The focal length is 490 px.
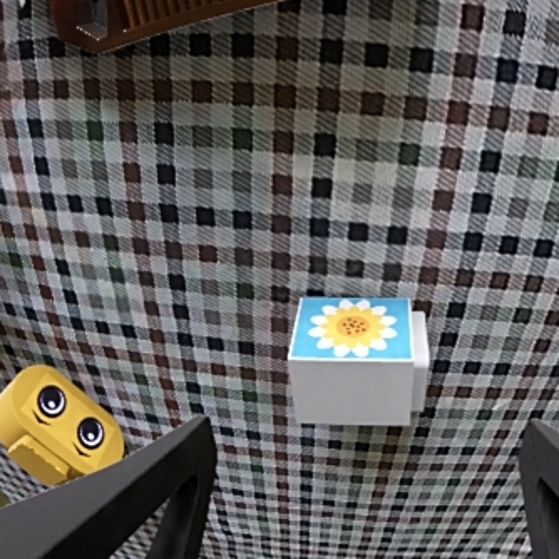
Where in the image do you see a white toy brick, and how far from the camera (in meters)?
[377, 375], 0.146 meters

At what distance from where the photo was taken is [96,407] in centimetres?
23.1

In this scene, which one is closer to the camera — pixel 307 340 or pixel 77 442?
pixel 307 340

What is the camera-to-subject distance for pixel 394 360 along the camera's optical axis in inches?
5.56

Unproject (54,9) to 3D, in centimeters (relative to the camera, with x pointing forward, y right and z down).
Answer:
(11.9, -7.0, -7.6)

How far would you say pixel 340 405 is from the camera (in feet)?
0.512

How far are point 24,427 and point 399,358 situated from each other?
0.166 m

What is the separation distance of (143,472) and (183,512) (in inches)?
1.04

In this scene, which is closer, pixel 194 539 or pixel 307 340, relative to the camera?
pixel 194 539

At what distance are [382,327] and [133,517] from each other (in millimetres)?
102

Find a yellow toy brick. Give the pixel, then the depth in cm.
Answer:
(27, 414), 19.9 cm

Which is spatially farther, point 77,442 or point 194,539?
point 77,442

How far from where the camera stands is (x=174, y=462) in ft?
0.302

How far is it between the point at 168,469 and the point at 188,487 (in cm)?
1.8

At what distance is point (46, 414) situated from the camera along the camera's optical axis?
20.7cm

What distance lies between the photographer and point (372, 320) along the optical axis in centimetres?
15.8

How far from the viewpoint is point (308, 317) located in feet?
0.534

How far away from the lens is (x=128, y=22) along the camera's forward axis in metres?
0.122

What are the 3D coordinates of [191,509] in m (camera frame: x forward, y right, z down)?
(0.100, -0.021, 0.051)
